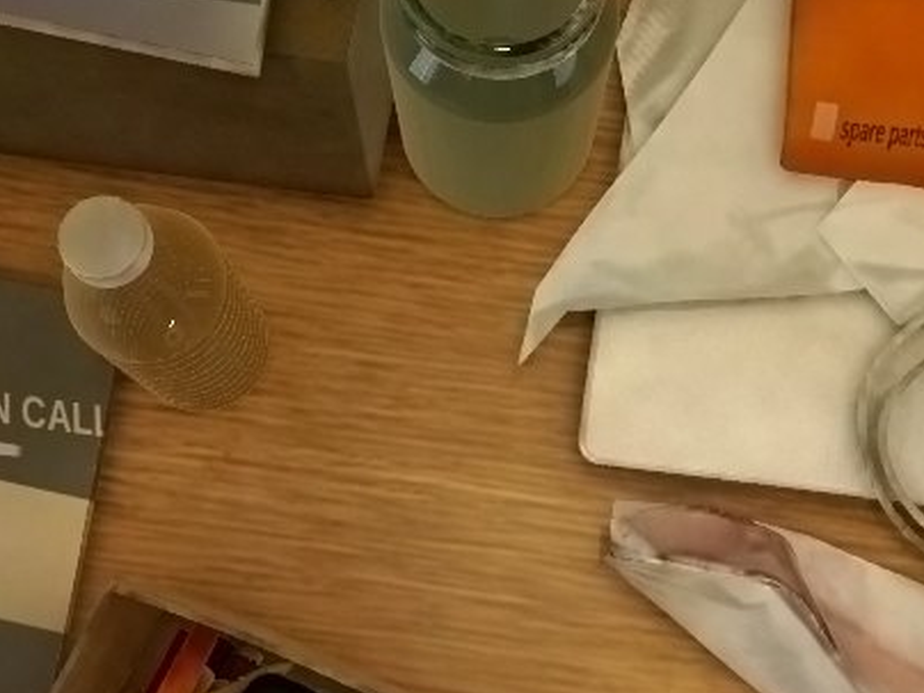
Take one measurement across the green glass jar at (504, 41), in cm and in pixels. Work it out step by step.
Physical size ≈ 8.8 cm
Edge pixels: (381, 41), (617, 41)
Size in pixels = 617 - 381 = 236 px
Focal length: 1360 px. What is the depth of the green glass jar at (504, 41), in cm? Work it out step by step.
Depth = focal length · physical size / size in pixels = 1360 · 8.8 / 236 = 50.7 cm
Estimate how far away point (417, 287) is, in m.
0.624
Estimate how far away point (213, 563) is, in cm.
58.8
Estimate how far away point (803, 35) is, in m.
0.628
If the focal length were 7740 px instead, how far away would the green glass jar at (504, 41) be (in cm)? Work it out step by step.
Depth = focal length · physical size / size in pixels = 7740 · 8.8 / 236 = 288.6 cm
